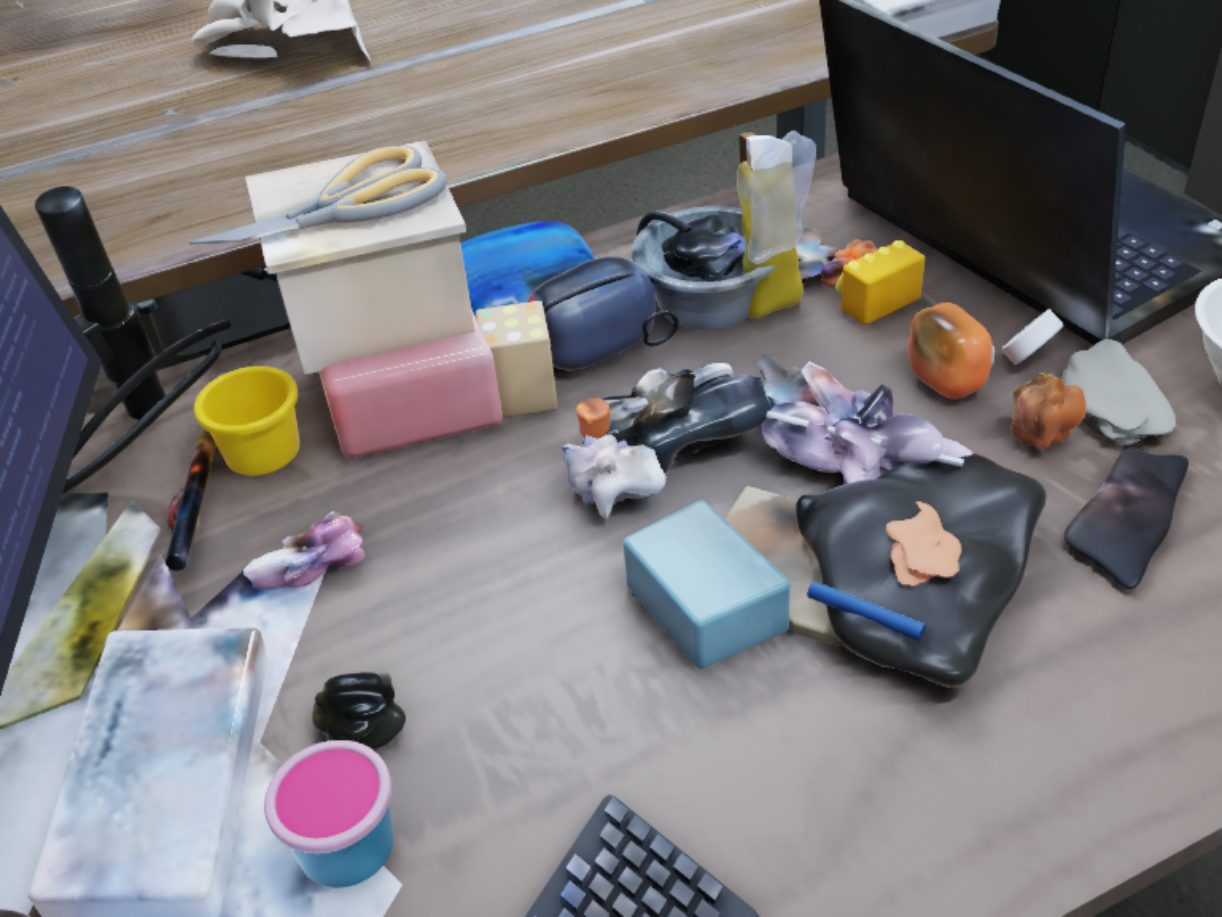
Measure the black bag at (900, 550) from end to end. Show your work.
Real size ≈ 15.8 cm
Edges: (797, 518), (1018, 588)
Apparent size = √((1018 − 797)² + (588 − 518)²) = 232 px
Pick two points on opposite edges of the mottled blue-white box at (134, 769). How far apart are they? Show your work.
Real size ≈ 11.1 cm
Edges: (70, 757), (243, 790)
Apparent size = √((243 − 70)² + (790 − 757)²) = 176 px
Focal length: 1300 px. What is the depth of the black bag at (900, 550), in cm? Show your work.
Distance = focal length × real size / apparent size = 1300 × 15.8 / 232 = 88.5 cm
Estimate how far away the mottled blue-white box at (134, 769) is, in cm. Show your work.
Distance = focal length × real size / apparent size = 1300 × 11.1 / 176 = 82.0 cm
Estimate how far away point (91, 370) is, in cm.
92.7
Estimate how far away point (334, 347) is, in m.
1.01
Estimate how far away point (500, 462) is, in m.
1.03
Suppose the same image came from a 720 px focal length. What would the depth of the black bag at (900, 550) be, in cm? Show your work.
Distance = focal length × real size / apparent size = 720 × 15.8 / 232 = 49.0 cm
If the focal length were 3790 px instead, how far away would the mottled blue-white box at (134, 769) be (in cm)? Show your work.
Distance = focal length × real size / apparent size = 3790 × 11.1 / 176 = 239.0 cm
